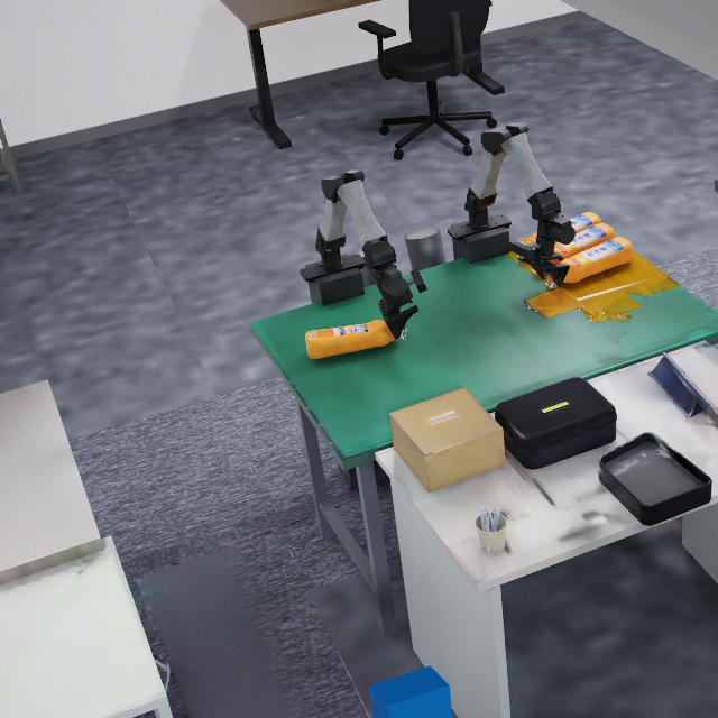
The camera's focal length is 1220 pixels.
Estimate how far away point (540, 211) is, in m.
3.54
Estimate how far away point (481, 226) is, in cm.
388.5
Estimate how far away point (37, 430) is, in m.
3.35
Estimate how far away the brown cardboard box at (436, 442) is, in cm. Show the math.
True span ≈ 26.3 cm
Endpoints: (399, 456), (495, 421)
Span in pixels = sqrt((495 - 399)^2 + (456 - 421)^2) = 102 px
Distance = focal length * true span / span in pixels = 1220 * 26.3 / 102 = 314.6 cm
